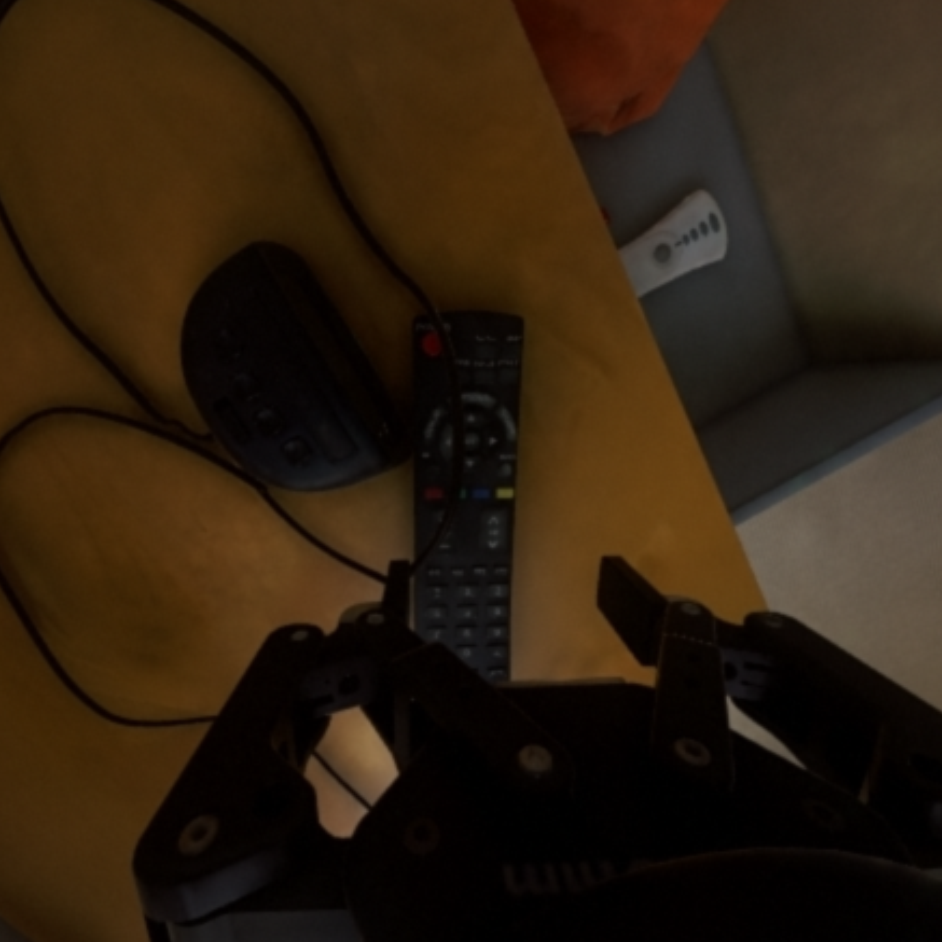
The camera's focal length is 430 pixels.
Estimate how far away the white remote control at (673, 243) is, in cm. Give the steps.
Physical size: about 5.0 cm
Edge pixels: (662, 218), (686, 271)
Size in pixels = sqrt((686 - 662)^2 + (271 - 218)^2) = 58 px
Depth = focal length * physical size / size in pixels = 430 * 5.0 / 58 = 37.1 cm
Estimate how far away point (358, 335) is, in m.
0.197
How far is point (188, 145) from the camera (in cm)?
17.5
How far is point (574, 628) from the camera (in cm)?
24.3
